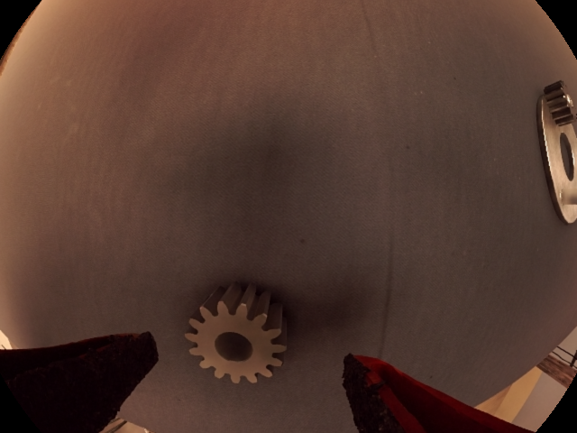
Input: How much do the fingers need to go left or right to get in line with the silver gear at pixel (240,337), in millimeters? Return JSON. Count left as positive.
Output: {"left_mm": 12}
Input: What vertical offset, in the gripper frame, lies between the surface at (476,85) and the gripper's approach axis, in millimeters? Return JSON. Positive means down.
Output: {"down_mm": -142}
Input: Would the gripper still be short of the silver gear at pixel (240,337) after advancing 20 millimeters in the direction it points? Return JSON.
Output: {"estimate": true}
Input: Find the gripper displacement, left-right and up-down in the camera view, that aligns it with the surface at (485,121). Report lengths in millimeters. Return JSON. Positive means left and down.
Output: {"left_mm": -143, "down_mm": -114}
